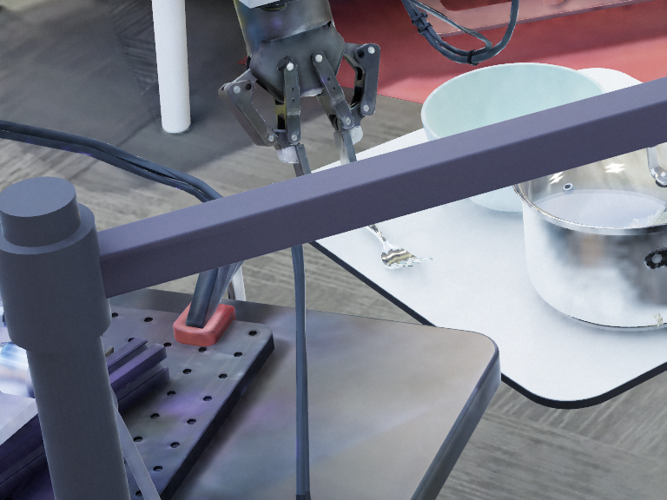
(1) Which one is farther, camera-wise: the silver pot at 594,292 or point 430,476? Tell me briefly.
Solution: Probably the silver pot at 594,292.
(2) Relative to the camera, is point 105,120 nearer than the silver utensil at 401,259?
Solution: No
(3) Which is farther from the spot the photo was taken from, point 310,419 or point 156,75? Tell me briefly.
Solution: Probably point 156,75.
